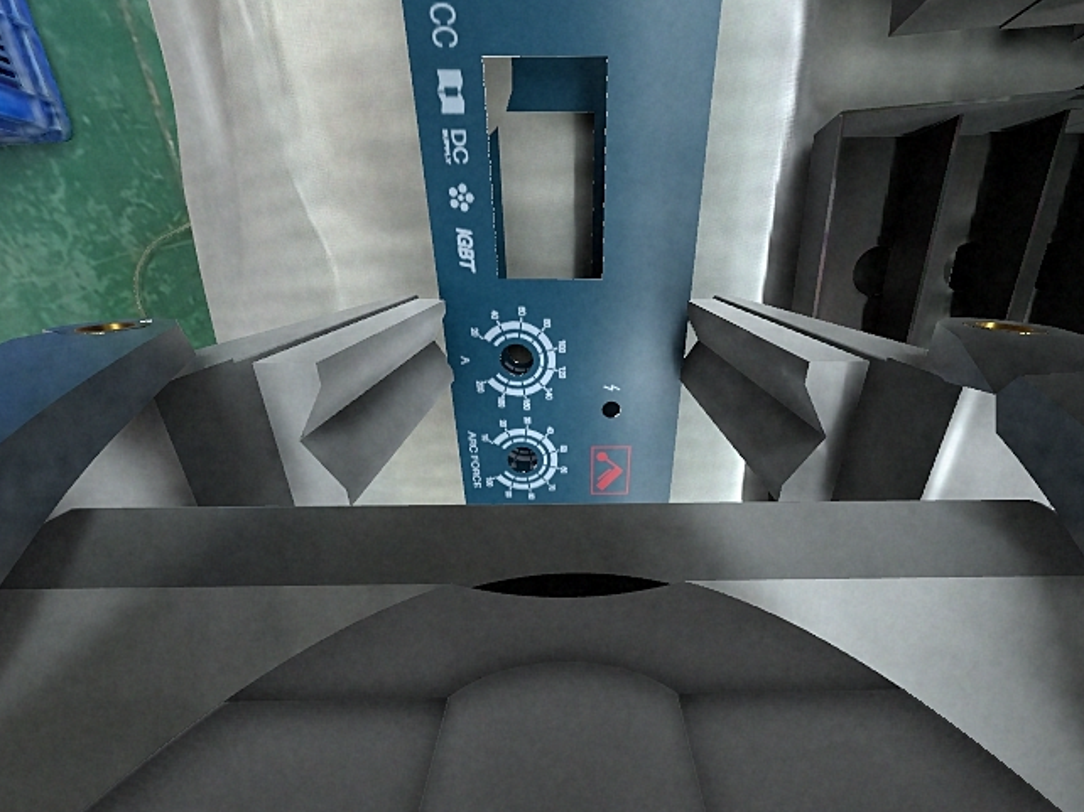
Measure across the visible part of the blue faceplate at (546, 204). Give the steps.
Physical size ≈ 6.2 cm
Edge pixels: (427, 204), (700, 204)
Size in pixels = 700 − 427 = 273 px
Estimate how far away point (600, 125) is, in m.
0.103
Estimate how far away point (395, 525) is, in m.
0.019
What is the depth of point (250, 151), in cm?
11.9
